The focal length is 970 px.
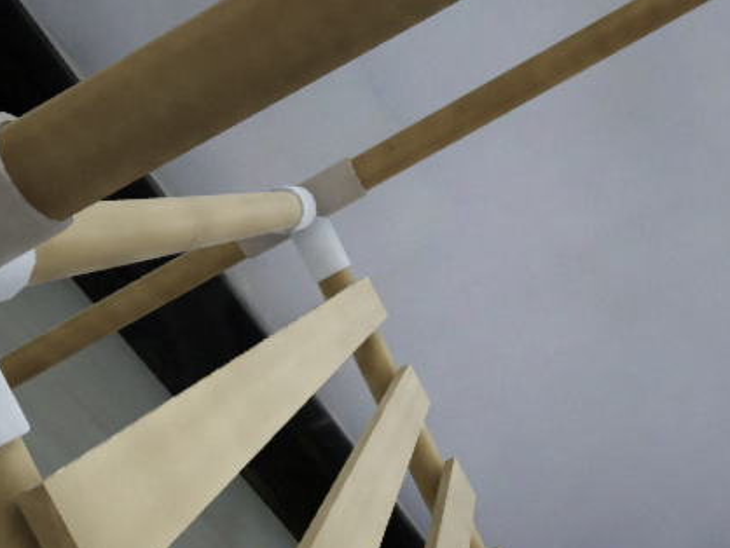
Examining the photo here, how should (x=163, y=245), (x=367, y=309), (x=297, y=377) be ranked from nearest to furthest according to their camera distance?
(x=163, y=245), (x=297, y=377), (x=367, y=309)

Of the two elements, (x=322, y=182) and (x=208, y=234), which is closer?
(x=208, y=234)

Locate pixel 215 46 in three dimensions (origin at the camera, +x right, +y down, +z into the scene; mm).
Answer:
(-22, -34, 144)

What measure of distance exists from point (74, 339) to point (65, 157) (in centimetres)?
36.5

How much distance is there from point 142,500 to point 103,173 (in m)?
0.065

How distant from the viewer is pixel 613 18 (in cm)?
44.6

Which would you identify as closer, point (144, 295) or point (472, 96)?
point (472, 96)

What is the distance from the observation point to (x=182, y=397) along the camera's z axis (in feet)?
0.721

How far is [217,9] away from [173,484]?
0.318ft

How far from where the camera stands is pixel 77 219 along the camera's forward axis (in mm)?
225

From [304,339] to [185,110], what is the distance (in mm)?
191

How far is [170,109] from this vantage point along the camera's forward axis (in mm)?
146

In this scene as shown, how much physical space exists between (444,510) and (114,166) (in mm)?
297

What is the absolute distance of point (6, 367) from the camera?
19.77 inches

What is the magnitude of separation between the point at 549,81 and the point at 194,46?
1.092ft

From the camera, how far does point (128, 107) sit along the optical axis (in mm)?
147

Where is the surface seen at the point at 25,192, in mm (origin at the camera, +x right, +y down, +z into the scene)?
(-52, -12, 151)

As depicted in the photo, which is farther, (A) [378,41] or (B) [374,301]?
(B) [374,301]

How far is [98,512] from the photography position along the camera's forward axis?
0.547 ft

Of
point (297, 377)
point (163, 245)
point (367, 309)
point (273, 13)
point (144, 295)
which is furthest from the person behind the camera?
point (144, 295)

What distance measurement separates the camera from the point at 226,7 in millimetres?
145

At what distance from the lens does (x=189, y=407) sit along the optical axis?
220mm

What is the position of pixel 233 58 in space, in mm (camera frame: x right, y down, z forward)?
(-19, -32, 144)
